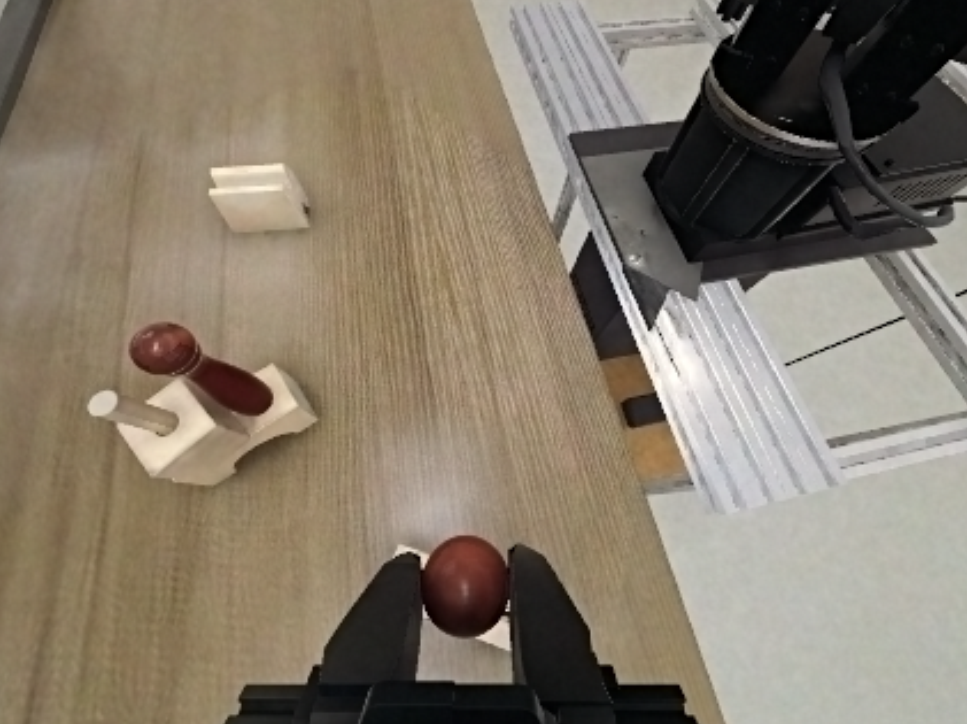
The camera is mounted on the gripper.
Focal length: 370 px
**From the fingertips, how would one move along the gripper's axes to arrive at the wooden block at (292, 403)? Use cm. Round it. Number only. Positive means left and up and forward.**
+9, +3, +8

**Checking alignment with the wooden dowel: does the arm go left or right?**
left

**Forward gap along the approach axis between gripper tips and the grooved wooden block at (240, 205)? Use cm. Round it. Number only.**
16

**How far to the left or right of where the gripper is pointing is the grooved wooden block at (240, 205)? Use cm. Round it. Number only. Use signs: + is left.**
+15

**How far must I translate sideways so my jaws align with the dark red bowling pin at (223, 382)? Use cm. Round it. Number only. Count left as positive.**
+10

